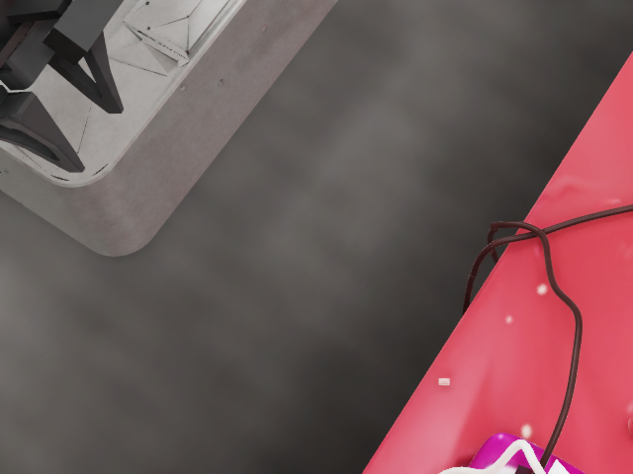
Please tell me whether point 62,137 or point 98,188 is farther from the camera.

Point 98,188.

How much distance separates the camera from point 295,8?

2.00 m from the camera.

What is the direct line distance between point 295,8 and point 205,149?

About 0.19 m, straight-line.

